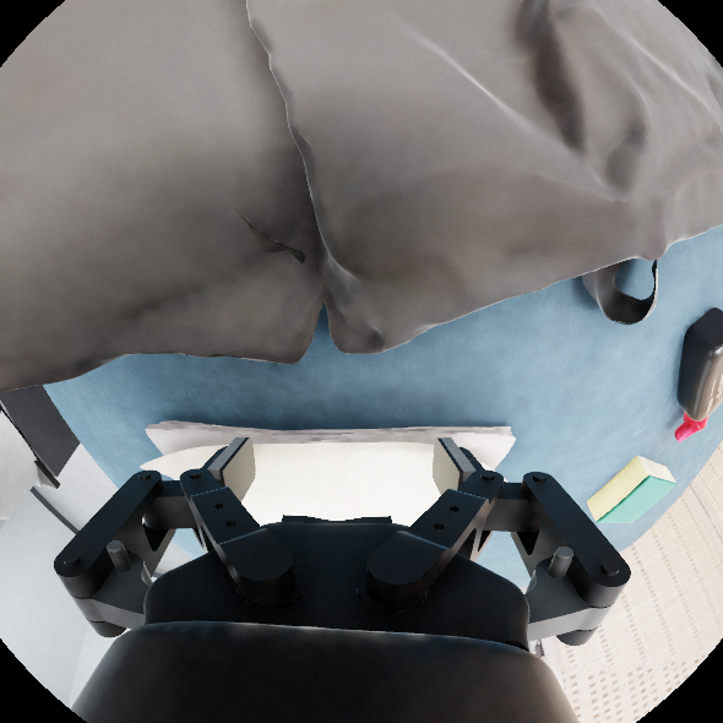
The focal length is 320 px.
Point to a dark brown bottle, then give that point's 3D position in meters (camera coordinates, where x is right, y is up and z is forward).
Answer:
(717, 335), at (0.217, 0.014, 0.104)

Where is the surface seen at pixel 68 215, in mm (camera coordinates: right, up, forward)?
(-90, 44, 60)

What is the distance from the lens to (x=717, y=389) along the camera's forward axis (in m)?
0.117

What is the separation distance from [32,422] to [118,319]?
33.2 centimetres

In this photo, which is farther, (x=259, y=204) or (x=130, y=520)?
(x=259, y=204)

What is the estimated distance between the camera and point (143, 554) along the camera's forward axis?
0.068 metres

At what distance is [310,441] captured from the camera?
15.2 centimetres

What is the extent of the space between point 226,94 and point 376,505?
22.7cm

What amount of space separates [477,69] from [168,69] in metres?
0.096

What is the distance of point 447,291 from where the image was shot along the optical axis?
0.279 feet

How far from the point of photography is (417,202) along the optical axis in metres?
0.062

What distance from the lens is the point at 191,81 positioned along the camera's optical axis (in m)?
0.062

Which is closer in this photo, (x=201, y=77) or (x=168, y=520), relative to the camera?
(x=201, y=77)

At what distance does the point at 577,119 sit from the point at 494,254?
0.055m

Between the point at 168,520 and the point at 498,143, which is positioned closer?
the point at 498,143

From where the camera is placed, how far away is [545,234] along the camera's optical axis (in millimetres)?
80

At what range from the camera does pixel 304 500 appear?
19.3 centimetres

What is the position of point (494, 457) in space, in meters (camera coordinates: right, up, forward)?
(0.077, -0.056, 0.168)
